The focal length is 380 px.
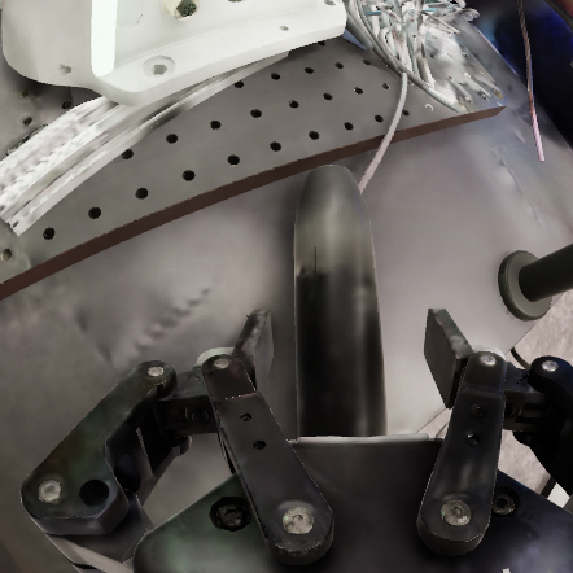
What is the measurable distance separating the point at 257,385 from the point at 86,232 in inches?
4.35

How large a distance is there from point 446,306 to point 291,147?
0.427ft

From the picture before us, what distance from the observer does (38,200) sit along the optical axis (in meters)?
0.152

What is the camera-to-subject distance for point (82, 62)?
0.137 meters

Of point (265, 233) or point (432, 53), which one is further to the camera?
point (432, 53)

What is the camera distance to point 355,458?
7.2 centimetres

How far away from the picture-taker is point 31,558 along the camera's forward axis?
0.406 ft

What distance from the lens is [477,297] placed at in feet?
0.715

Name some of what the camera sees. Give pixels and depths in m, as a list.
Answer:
- black cylinder [342,385]: 0.144 m

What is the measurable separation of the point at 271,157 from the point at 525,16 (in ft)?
1.120

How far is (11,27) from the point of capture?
0.405 feet

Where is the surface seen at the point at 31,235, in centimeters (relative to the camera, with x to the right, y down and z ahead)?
(-12.4, -2.2, 15.3)

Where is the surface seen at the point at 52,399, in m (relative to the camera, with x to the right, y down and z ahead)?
(-0.112, 0.055, 0.151)

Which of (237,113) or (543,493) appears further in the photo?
(543,493)

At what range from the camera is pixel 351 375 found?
0.146 m

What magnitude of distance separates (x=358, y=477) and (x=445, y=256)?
0.185 meters

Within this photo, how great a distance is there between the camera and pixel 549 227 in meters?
0.256

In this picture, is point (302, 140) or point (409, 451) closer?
point (409, 451)
